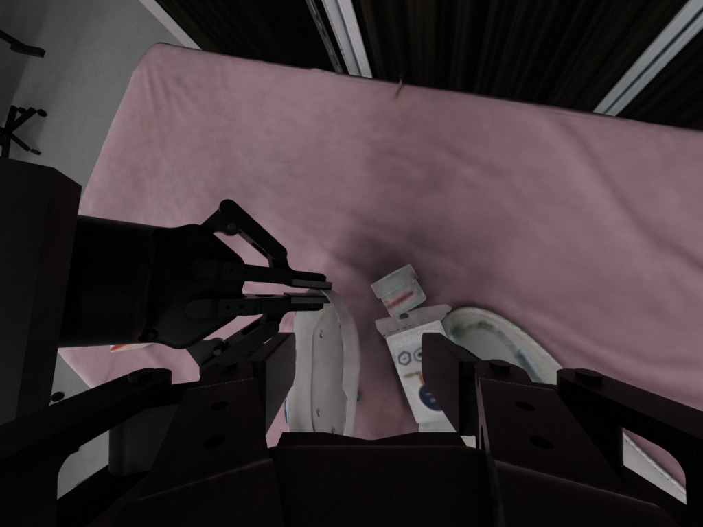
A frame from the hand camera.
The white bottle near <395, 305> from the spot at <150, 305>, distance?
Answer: 21.9 cm
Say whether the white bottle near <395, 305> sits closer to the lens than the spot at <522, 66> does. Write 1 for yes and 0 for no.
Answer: 1
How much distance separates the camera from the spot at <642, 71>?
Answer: 60.5 cm
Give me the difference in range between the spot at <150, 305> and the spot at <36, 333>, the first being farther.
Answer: 6.2 cm
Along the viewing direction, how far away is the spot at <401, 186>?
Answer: 34.6 cm
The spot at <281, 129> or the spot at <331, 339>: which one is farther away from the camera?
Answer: the spot at <281, 129>
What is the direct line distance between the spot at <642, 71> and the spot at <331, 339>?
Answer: 98.3 cm
